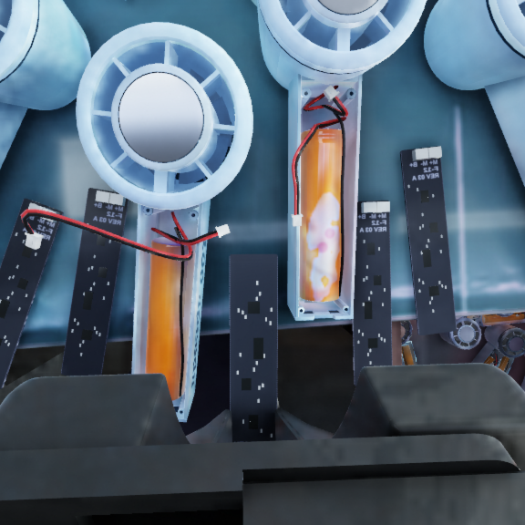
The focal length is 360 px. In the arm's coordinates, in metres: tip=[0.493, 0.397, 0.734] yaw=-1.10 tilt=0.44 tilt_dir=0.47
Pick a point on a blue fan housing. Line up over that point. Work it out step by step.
Blue fan housing: pixel (145, 109)
Going straight down, the gripper lands at: (245, 271)
Error right in the picture ~ -0.033 m
Error up in the picture ~ 0.117 m
Picture right, in the arm's axes = (cos(yaw), sin(yaw)) = (cos(-1.10), sin(-1.10)) = (0.454, -0.891)
Picture up, in the arm's axes = (-sin(yaw), cos(yaw)) = (0.891, 0.454)
Move = error right * picture right + error up * picture up = -0.033 * (0.454, -0.891) + 0.117 * (0.891, 0.454) = (0.089, 0.083) m
New position = tip + move = (0.493, 0.397) + (0.089, 0.083) = (0.582, 0.480) m
Distance to move = sqrt(0.089**2 + 0.083**2) = 0.122 m
Already lined up (within 0.02 m)? 0.122 >= 0.02, so no
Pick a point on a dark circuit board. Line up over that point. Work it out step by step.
Dark circuit board: pixel (433, 307)
Going straight down, the gripper lands at: (245, 271)
Error right in the picture ~ 0.094 m
Error up in the picture ~ 0.039 m, ignoring height (the point only appears below the landing spot because of the viewpoint)
Picture right, in the arm's axes = (cos(yaw), sin(yaw)) = (cos(-1.10), sin(-1.10)) = (0.454, -0.891)
Picture up, in the arm's axes = (-sin(yaw), cos(yaw)) = (0.891, 0.454)
Move = error right * picture right + error up * picture up = 0.094 * (0.454, -0.891) + 0.039 * (0.891, 0.454) = (0.077, -0.066) m
New position = tip + move = (0.493, 0.397) + (0.077, -0.066) = (0.570, 0.331) m
Distance to move = sqrt(0.077**2 + (-0.066)**2) = 0.101 m
Already lined up (within 0.02 m)? 0.101 >= 0.02, so no
